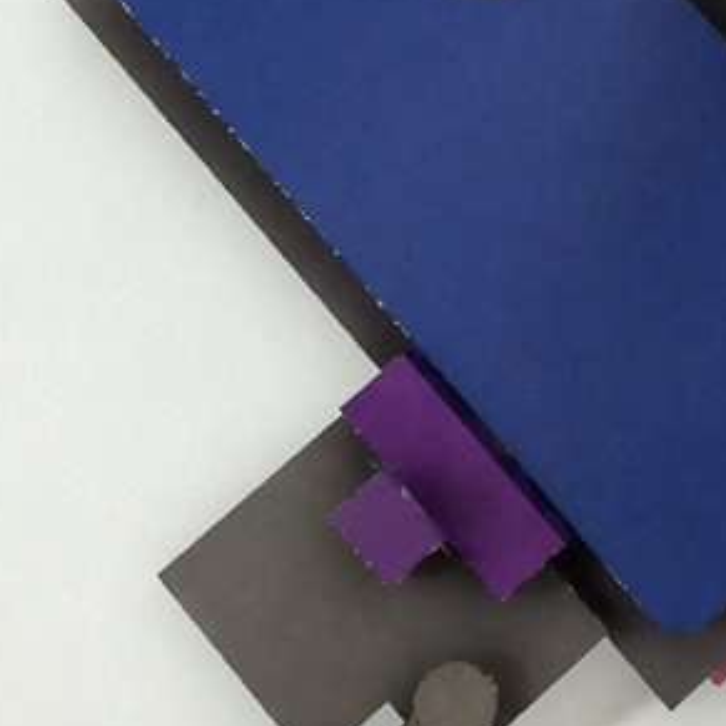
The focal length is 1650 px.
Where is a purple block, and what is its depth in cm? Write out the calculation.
Pixel: (387, 552)
Edges: (361, 554), (419, 506)
Size in the image = √((419 - 361)² + (554 - 506)²) = 75 px
Physical size ≈ 1.3 cm
Distance = focal length · physical size / size in the image = 1650 · 1.3 / 75 = 28.6 cm
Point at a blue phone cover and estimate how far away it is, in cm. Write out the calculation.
Pixel: (505, 11)
Edges: (384, 307), (713, 25)
Size in the image = √((713 - 384)² + (307 - 25)²) = 433 px
Physical size ≈ 8.4 cm
Distance = focal length · physical size / size in the image = 1650 · 8.4 / 433 = 32.0 cm
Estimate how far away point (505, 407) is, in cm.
30.8
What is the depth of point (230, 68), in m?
0.32
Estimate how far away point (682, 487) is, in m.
0.30
